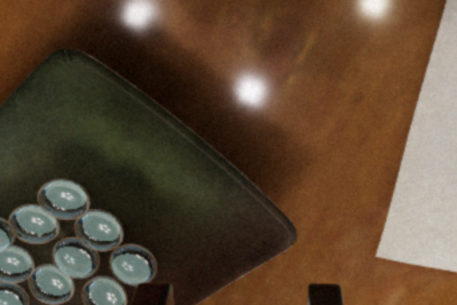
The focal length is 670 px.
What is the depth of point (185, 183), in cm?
22.6
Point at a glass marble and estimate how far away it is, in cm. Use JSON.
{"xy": [61, 195], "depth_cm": 22.9}
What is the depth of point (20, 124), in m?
0.214
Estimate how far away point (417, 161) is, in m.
0.254
